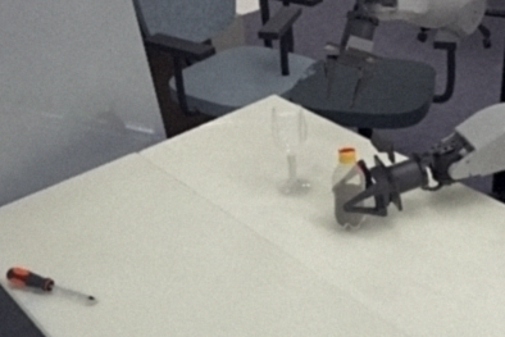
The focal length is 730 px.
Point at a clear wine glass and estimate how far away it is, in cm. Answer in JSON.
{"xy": [289, 117], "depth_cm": 134.9}
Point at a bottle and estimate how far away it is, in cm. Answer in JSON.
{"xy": [349, 183], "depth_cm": 127.5}
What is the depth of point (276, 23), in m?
2.442
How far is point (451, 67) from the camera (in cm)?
241.2
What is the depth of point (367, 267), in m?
1.242
